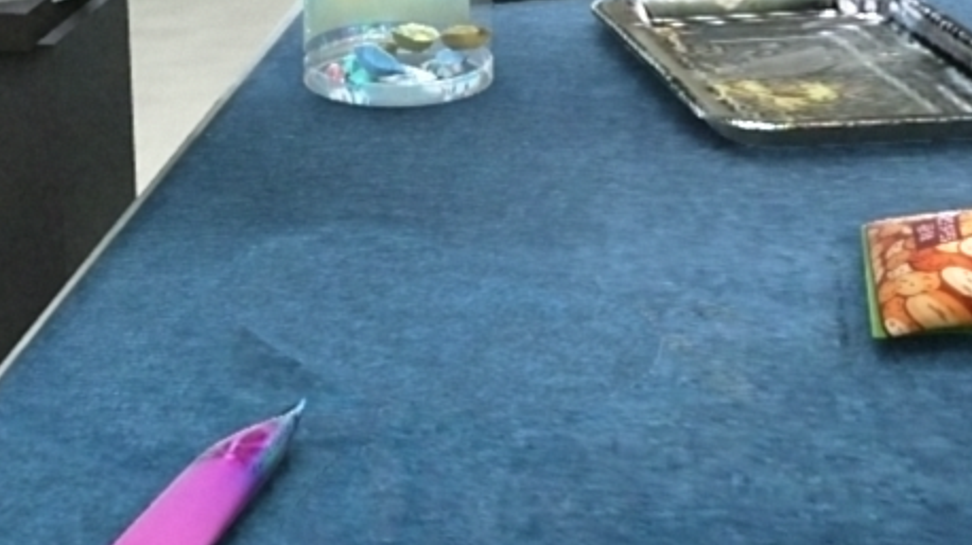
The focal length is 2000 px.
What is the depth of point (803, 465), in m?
0.653
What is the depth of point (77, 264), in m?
1.180
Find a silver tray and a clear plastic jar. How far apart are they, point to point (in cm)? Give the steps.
Silver tray: pixel (820, 68), depth ~ 108.5 cm
Clear plastic jar: pixel (431, 32), depth ~ 100.9 cm
Offset across the image ~ 20.7 cm
Depth offset = 108.5 - 100.9 = 7.6 cm
Total distance = sqrt(offset across the image**2 + depth offset**2) = sqrt(20.7**2 + 7.6**2) = 22.1 cm
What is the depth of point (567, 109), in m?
1.015
